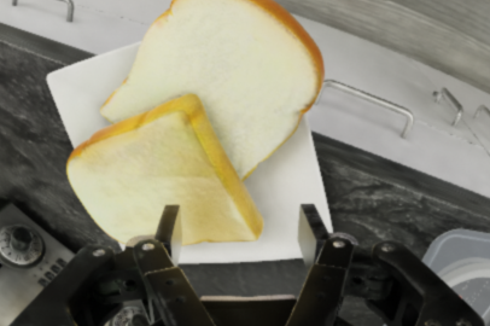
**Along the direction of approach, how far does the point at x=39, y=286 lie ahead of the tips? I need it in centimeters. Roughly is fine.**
Approx. 8 centimeters

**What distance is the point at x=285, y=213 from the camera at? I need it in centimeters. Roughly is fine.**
Approx. 26 centimeters

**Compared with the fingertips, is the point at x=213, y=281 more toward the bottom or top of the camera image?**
Bottom

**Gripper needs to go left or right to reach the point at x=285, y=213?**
Right

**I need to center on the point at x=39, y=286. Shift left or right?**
Left

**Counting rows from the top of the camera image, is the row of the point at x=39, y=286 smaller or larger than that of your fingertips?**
Larger

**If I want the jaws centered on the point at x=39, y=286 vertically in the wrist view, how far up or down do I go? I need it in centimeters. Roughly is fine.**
13 centimeters down

